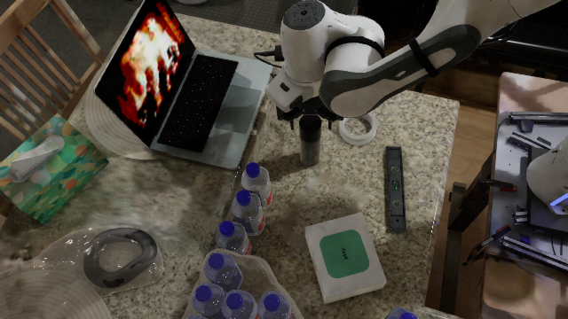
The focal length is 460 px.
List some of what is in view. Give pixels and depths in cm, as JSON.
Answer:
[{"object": "green tissue box", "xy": [61, 174], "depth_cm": 96.7}, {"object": "wooden chair", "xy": [15, 25], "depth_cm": 118.7}, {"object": "black spirit level", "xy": [396, 159], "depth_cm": 115.7}, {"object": "open laptop", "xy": [143, 81], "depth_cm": 103.1}]

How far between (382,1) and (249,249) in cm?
183.2

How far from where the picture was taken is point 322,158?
1.187m

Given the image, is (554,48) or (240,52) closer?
(240,52)

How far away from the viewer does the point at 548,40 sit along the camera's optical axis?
1816mm

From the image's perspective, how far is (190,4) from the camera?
2.656 meters

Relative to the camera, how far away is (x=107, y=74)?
930 millimetres

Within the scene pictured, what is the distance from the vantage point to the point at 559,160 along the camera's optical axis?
1002 millimetres

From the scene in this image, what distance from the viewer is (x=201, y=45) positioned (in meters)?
1.227

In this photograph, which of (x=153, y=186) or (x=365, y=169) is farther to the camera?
(x=365, y=169)

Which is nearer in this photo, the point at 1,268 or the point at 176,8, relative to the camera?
the point at 1,268

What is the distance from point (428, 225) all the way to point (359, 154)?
0.803 feet

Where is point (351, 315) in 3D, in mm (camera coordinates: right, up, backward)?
(147, -342, -1004)

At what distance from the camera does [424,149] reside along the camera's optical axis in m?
1.184

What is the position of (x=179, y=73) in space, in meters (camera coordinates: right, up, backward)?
(-0.263, 0.216, -1.154)

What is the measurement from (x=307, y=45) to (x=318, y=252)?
46.7cm

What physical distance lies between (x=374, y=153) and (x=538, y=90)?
1.742ft

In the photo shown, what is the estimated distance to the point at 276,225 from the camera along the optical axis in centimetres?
110.9
